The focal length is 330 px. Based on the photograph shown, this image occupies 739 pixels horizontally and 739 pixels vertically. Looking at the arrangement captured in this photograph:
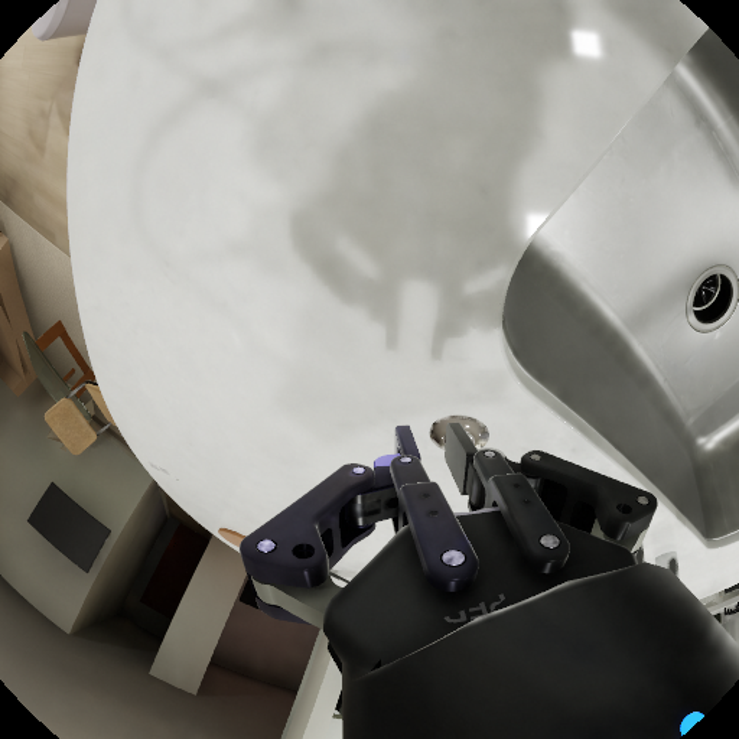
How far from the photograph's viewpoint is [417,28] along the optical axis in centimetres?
8.9

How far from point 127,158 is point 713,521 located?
96.6cm

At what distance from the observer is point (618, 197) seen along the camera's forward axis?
0.277 metres

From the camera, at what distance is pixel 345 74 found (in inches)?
4.39

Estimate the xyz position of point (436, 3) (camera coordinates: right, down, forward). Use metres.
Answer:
(0.029, -0.159, 0.078)

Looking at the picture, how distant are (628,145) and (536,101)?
0.289m

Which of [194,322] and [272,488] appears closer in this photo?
[194,322]

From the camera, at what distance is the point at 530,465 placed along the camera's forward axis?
11.2 cm

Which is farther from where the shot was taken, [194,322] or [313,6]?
[194,322]

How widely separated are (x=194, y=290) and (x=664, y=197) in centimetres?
51.6

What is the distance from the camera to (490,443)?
0.824 feet

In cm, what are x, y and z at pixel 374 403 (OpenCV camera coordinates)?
(0.4, 2.6, 25.3)

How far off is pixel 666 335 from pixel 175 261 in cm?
61.6

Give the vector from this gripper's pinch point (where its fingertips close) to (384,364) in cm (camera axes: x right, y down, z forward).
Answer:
(-1.9, -4.1, 5.7)

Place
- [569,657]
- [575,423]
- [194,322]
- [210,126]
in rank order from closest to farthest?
[569,657]
[210,126]
[575,423]
[194,322]

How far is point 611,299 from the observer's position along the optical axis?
1.181ft

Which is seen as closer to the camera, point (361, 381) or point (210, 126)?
point (210, 126)

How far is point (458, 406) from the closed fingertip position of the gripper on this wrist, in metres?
0.074

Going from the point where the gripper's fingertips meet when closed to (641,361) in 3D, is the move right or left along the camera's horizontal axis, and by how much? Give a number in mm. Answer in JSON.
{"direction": "right", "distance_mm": 391}

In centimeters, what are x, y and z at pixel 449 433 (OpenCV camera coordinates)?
(4.0, 3.2, 16.0)

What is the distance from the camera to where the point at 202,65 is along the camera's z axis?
0.112 metres

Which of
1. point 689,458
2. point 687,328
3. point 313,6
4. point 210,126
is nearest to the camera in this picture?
point 313,6

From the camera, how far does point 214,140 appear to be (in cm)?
14.4

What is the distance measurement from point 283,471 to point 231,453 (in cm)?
7.5

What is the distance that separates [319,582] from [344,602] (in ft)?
0.043

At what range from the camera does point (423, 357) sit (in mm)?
212

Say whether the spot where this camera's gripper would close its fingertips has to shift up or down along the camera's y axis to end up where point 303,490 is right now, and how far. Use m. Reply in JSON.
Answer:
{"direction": "down", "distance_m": 0.117}
